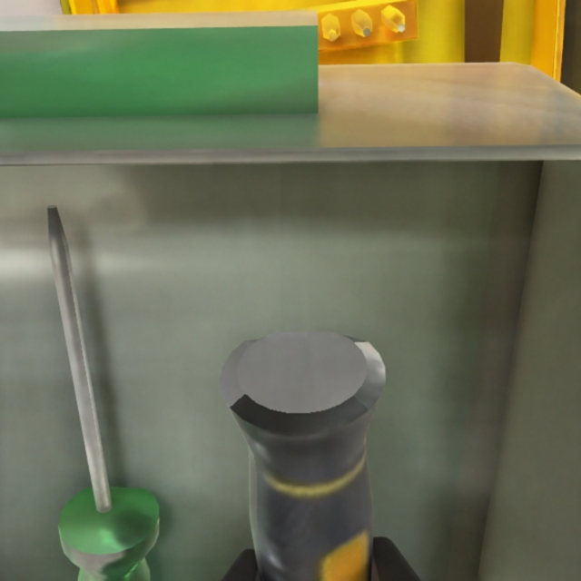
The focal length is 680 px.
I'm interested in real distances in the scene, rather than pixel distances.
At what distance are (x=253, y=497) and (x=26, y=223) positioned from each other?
7.1 cm

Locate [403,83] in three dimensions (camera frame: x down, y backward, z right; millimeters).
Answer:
(-30, -98, 16)

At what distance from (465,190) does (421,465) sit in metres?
0.065

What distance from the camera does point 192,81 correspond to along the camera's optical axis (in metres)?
0.082

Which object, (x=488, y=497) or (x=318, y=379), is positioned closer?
(x=318, y=379)

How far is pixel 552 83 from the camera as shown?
0.098m

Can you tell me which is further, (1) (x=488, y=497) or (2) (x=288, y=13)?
(1) (x=488, y=497)

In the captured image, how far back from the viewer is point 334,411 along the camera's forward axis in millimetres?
75

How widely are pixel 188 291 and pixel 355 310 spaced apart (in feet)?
0.108

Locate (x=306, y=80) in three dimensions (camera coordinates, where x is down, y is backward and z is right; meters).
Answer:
(-0.025, -0.081, 0.002)

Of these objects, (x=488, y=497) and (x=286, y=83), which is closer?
(x=286, y=83)

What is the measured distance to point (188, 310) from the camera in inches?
5.30

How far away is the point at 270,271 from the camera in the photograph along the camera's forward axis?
13.0 cm

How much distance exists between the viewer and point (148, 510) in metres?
0.150

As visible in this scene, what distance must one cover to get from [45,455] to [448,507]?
0.305ft

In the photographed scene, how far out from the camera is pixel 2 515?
0.533ft

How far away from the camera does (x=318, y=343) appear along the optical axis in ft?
0.276

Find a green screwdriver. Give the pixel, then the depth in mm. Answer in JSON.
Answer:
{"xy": [118, 541], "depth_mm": 142}
